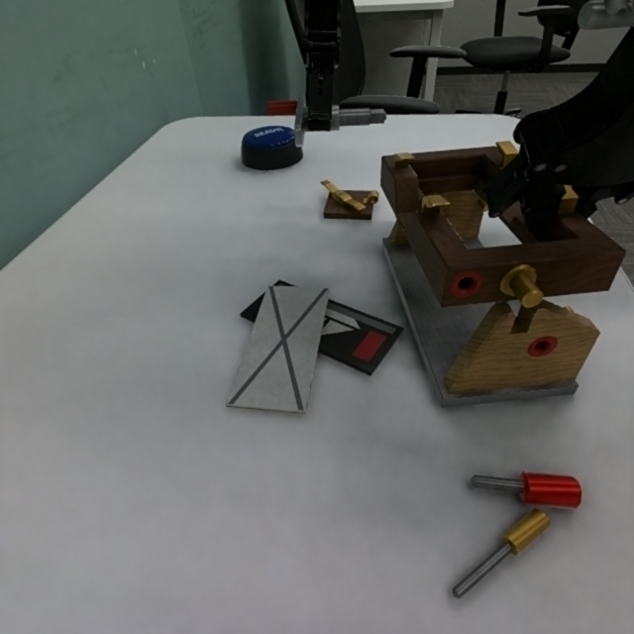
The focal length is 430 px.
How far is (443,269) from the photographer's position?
0.705ft

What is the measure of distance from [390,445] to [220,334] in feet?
0.54

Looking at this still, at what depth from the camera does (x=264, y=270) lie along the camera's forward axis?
417 millimetres

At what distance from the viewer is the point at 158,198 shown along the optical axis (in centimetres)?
54.3

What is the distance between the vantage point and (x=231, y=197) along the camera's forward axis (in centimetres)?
53.5

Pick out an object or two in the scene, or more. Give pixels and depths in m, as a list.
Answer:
- lock pin (547, 487): 0.230 m
- thin rectangular sheet (281, 342): 0.335 m
- brown rectangular panel (365, 202): 0.487 m
- hinge pin (531, 522): 0.223 m
- black rectangular panel (344, 323): 0.350 m

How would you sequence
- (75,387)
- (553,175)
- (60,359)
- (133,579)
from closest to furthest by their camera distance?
1. (553,175)
2. (133,579)
3. (75,387)
4. (60,359)

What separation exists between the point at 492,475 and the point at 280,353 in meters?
0.16

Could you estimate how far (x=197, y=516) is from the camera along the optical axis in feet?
0.80

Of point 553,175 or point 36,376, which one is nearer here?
point 553,175

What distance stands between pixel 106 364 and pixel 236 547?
0.596 feet

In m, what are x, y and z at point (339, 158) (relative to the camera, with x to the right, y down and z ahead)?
(0.031, -0.223, 0.607)

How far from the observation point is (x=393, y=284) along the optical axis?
0.39 m

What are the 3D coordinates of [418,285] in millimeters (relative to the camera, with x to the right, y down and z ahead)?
(87, -27, 371)

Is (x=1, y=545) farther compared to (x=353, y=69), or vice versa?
(x=353, y=69)

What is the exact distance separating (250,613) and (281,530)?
41 mm

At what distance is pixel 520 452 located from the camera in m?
0.26

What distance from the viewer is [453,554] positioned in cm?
22.4
